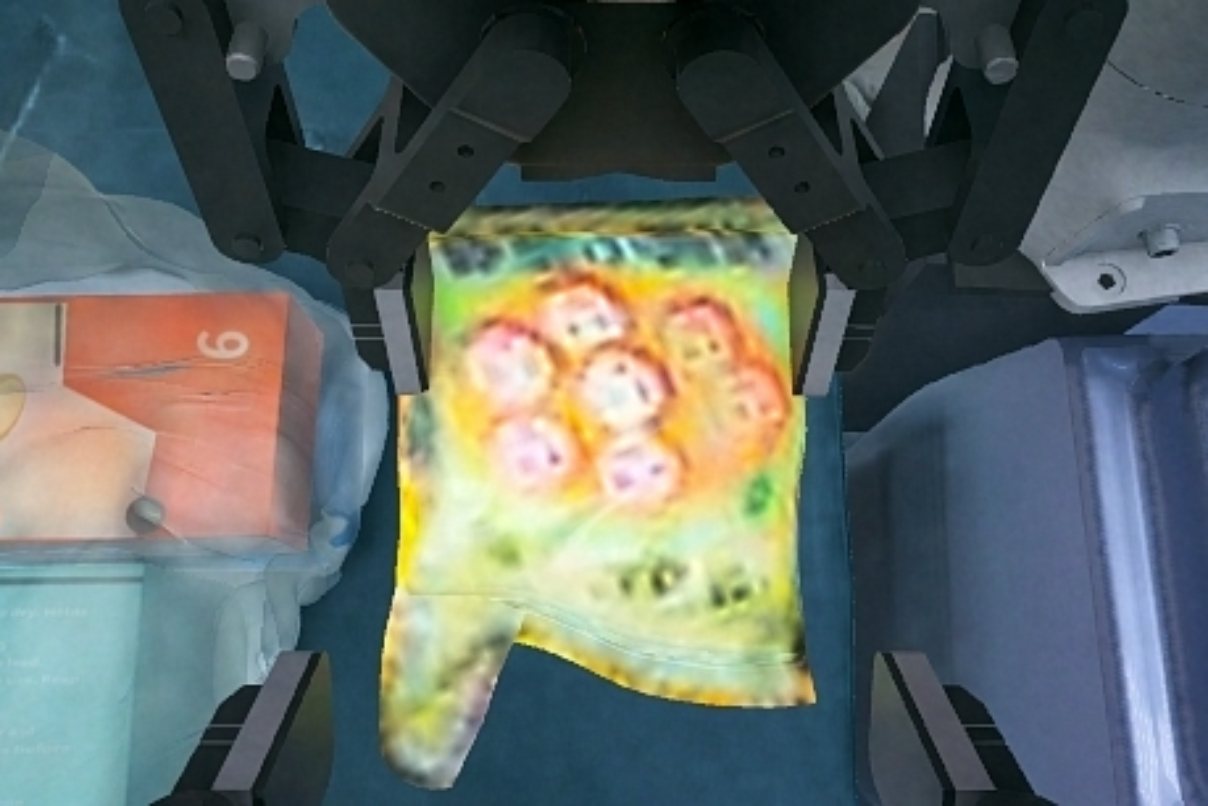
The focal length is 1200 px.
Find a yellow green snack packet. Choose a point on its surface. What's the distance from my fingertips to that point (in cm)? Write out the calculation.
Where the fingertips would meet: at (601, 684), depth ~ 19.4 cm
Yellow green snack packet: at (640, 533), depth ~ 22.5 cm
Forward = object depth - fingertip depth = 22.5 - 19.4 = 3.1 cm
Right of the fingertips ~ 0.8 cm
Down from the fingertips ~ -1.9 cm
Total distance = sqrt(forward**2 + right**2 + down**2) = sqrt(3.1**2 + 0.8**2 + (-1.9)**2) = 3.7 cm
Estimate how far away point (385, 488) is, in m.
0.556
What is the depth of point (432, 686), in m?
0.222
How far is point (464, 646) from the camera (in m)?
0.225
